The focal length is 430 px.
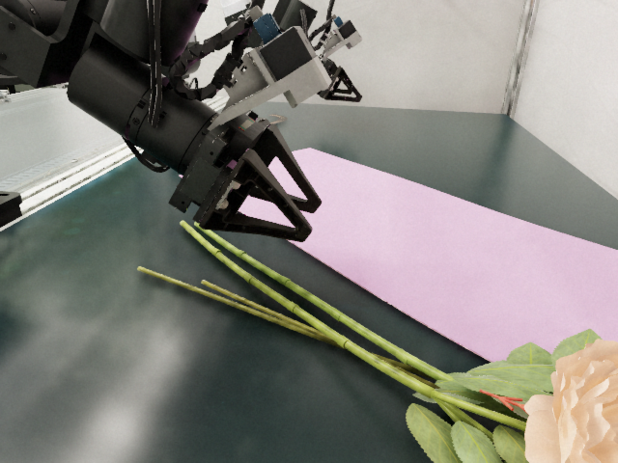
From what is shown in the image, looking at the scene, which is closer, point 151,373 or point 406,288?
point 151,373

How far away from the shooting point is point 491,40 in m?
1.089

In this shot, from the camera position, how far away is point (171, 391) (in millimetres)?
268

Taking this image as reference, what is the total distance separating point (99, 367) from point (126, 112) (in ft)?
0.580

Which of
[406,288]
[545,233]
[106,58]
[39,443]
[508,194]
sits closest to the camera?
[39,443]

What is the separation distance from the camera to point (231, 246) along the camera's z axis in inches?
16.75

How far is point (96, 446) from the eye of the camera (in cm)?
23.3

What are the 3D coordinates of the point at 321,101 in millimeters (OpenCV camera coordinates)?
(34, -365, 1217)

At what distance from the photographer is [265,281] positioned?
382mm

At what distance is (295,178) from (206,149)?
10.1 centimetres

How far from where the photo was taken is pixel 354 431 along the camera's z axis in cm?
24.6

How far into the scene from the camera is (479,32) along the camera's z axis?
3.558ft

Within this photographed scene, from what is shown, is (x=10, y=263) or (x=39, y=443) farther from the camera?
(x=10, y=263)

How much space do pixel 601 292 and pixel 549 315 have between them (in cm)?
7.1

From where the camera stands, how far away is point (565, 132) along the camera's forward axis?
831 mm

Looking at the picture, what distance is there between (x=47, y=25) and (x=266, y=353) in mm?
273

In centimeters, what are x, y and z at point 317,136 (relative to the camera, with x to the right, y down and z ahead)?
(1.6, -18.7, 85.2)
